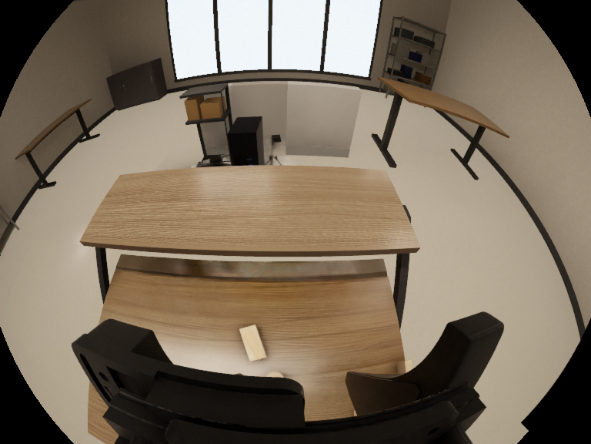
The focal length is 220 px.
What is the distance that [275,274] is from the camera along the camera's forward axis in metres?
0.41

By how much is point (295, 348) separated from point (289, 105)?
5.598 feet

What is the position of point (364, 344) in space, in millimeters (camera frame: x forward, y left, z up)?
(329, -123, -217)

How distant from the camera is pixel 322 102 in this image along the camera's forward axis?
1.56 meters

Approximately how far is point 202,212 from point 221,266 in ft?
0.45

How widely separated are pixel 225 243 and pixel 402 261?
31.3 centimetres

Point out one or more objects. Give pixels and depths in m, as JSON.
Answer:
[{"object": "wooden block", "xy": [250, 339], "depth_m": 0.318}]

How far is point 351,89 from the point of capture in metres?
1.46

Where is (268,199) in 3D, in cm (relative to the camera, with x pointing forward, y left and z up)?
(35.8, 4.6, 3.8)

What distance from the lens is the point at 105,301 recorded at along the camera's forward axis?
0.33 m

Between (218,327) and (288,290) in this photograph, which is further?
(288,290)

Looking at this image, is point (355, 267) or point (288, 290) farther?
point (355, 267)

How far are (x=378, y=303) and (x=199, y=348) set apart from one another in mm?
344

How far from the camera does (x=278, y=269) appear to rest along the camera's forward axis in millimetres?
422

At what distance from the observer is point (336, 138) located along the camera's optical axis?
182.4 cm

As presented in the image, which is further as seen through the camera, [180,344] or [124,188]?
[124,188]

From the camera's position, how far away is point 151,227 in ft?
1.01

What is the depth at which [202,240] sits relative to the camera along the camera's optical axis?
0.979 ft
